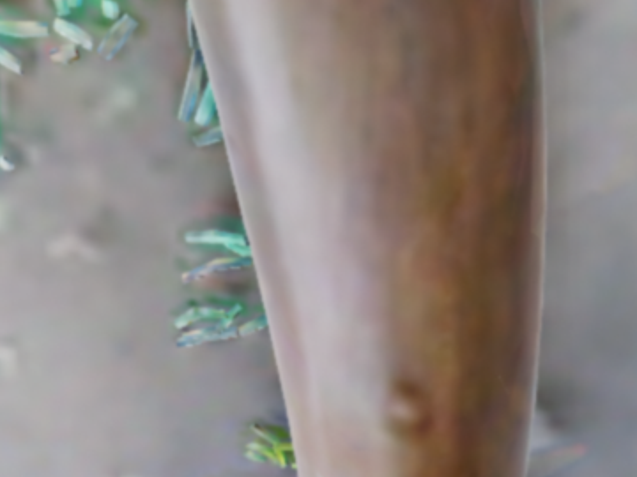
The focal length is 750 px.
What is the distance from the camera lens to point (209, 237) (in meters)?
0.089

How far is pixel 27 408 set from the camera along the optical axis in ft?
0.353

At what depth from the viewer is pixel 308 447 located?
67 mm

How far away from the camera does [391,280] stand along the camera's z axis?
0.052 metres

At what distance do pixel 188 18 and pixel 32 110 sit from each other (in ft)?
0.071

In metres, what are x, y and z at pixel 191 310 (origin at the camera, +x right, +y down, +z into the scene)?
(-0.015, 0.009, 0.096)

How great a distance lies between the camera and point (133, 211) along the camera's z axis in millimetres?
91

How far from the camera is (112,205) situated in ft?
0.297

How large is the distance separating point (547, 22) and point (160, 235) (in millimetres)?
50

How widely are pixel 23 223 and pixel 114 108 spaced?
0.063 feet

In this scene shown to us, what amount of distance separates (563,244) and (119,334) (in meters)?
0.057

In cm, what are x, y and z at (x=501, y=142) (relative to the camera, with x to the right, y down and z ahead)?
(1.2, -0.6, 5.0)

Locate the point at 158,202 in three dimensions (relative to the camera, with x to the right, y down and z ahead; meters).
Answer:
(-0.018, -0.004, 0.090)

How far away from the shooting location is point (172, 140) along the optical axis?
0.282 ft

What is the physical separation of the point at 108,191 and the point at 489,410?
52 mm

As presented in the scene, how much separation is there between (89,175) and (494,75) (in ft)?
0.182

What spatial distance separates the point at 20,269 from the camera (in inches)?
3.78

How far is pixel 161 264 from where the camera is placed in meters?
0.094
